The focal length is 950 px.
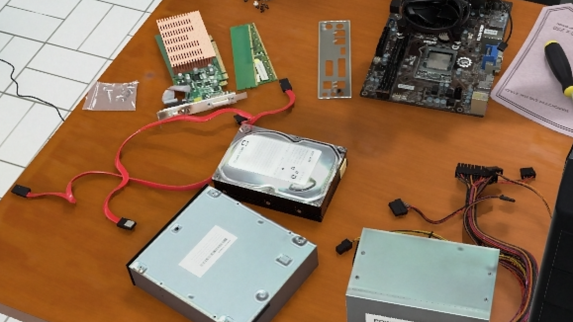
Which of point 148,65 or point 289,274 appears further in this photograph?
point 148,65

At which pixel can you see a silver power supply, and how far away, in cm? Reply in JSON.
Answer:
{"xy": [409, 314], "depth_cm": 92.5}

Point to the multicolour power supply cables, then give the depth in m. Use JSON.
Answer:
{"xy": [478, 172], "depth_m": 1.151}

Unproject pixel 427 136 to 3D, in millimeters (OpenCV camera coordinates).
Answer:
(186, -32, 1257)

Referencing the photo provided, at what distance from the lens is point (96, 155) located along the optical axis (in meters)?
1.28

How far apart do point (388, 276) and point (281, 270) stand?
181mm

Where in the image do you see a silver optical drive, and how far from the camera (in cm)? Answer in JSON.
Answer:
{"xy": [239, 263], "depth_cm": 109.5}

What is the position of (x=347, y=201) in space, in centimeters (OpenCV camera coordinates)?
(7.7, 5.2, 119.5)

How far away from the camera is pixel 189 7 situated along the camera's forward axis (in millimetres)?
1470

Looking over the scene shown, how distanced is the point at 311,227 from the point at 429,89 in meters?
0.28

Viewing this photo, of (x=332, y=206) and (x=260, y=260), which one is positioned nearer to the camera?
(x=260, y=260)

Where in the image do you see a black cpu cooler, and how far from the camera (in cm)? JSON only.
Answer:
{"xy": [427, 10], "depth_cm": 124.0}

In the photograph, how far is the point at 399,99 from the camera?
1.30 m

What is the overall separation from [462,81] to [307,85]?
21.5 centimetres

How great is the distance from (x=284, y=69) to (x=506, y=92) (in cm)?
31.2

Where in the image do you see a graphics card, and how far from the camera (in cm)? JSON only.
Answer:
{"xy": [183, 43], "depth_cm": 139.3}

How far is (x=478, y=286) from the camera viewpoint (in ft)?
3.02

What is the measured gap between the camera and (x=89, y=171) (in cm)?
126.2

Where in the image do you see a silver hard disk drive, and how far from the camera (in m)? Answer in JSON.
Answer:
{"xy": [251, 163], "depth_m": 1.203}

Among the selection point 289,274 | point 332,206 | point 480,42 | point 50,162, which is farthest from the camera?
point 480,42

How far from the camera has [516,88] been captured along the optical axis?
1.30 metres

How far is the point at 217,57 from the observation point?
4.525 ft

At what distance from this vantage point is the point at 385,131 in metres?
1.27
